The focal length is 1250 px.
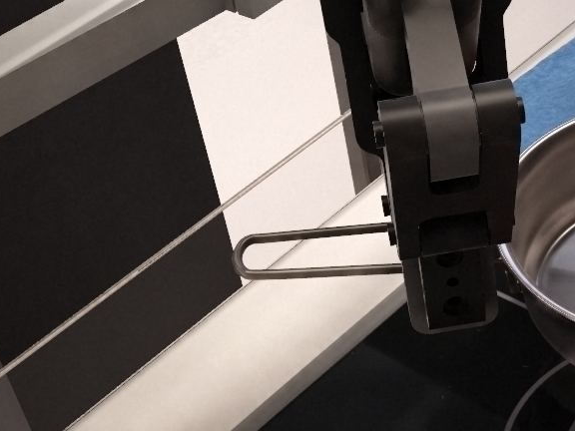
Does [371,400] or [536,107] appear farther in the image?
[536,107]

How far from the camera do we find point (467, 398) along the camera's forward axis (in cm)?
34.4

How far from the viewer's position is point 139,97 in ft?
1.895

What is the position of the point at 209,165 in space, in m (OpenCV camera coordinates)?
(-0.039, -0.025, 0.626)

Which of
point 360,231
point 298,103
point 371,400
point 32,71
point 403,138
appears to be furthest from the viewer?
point 298,103

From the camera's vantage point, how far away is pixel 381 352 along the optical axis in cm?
36.4

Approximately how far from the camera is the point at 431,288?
0.300 m

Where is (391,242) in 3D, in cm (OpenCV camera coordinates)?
(2.3, 0.6, 27.1)

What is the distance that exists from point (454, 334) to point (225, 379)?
69 millimetres

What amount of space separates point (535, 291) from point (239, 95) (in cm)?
121.4

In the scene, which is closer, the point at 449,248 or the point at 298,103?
the point at 449,248

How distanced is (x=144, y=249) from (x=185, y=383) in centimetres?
24.6

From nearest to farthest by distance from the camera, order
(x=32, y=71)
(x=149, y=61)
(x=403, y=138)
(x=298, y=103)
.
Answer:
(x=403, y=138) < (x=32, y=71) < (x=149, y=61) < (x=298, y=103)

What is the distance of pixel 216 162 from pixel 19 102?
0.973 metres

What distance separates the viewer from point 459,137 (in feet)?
0.735

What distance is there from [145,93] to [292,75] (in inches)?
37.10

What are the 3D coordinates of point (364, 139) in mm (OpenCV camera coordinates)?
(17, -17, 274)

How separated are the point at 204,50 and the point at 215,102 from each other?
128mm

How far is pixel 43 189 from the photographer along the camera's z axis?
0.556 m

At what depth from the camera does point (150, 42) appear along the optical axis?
0.451 metres

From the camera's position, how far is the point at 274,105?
1.468 meters

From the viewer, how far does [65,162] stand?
0.560m

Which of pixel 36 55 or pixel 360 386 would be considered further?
pixel 36 55
